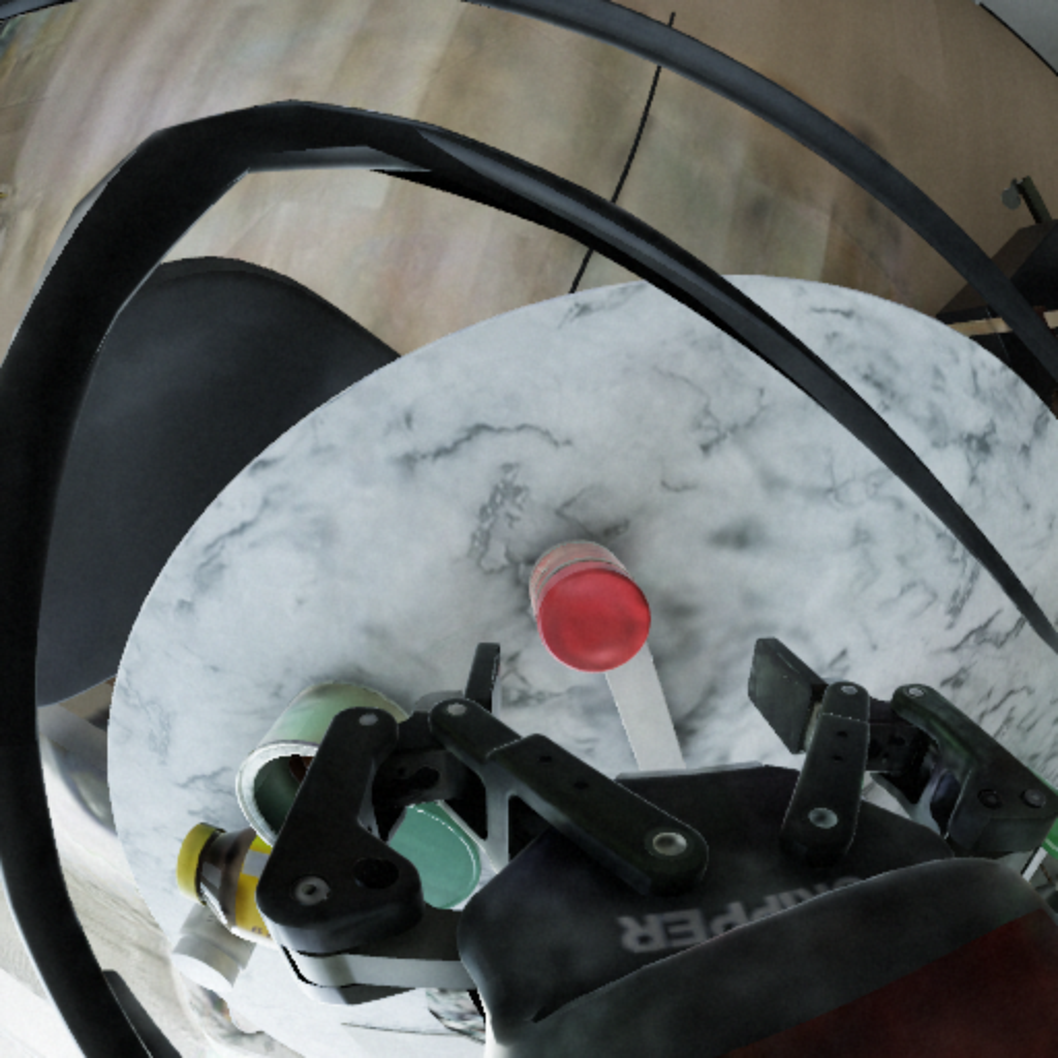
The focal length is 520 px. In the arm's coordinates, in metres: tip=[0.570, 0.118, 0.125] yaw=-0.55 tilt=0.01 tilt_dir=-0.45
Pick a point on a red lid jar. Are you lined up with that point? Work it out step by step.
Red lid jar: pixel (550, 558)
Where the gripper would land: (608, 619)
Gap right in the picture ≈ -0.020 m
Gap up in the picture ≈ 0.015 m
Picture right, in the arm's axes = (cos(yaw), sin(yaw)) = (cos(-0.55), sin(-0.55)) = (0.853, -0.523)
Picture up, in the arm's axes = (-sin(yaw), cos(yaw)) = (0.523, 0.853)
Move = gap right · picture right + gap up · picture up = -0.020 · (0.853, -0.523) + 0.015 · (0.523, 0.853) = (-0.009, 0.023) m
New position = tip + move = (0.570, 0.118) + (-0.009, 0.023) = (0.561, 0.141) m
Length of the move = √((-0.009)² + 0.023²) = 0.025 m
Lined up (within 0.02 m)? 0.025 ≥ 0.02, so no
